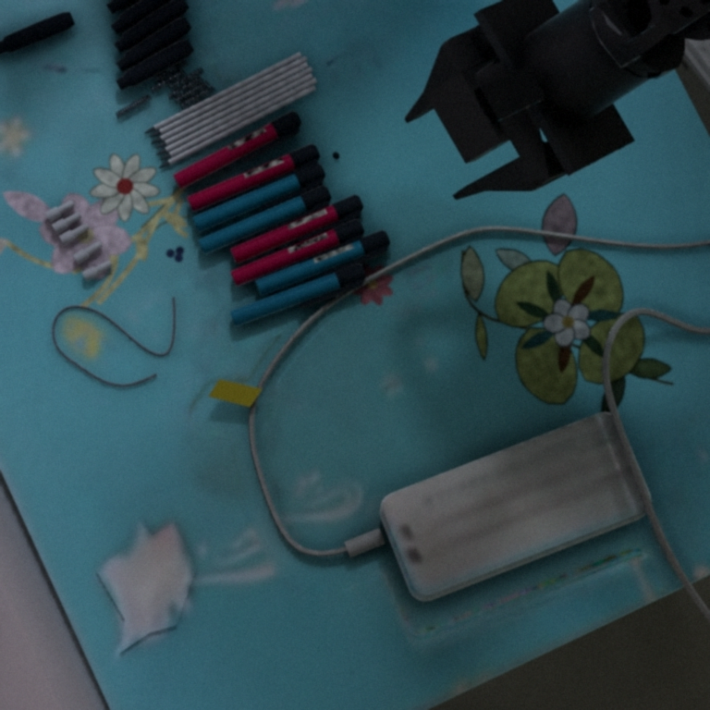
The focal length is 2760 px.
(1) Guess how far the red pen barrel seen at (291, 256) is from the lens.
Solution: ~165 centimeters
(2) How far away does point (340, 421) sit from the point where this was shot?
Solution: ~165 centimeters
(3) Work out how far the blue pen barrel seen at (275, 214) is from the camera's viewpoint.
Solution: ~166 centimeters
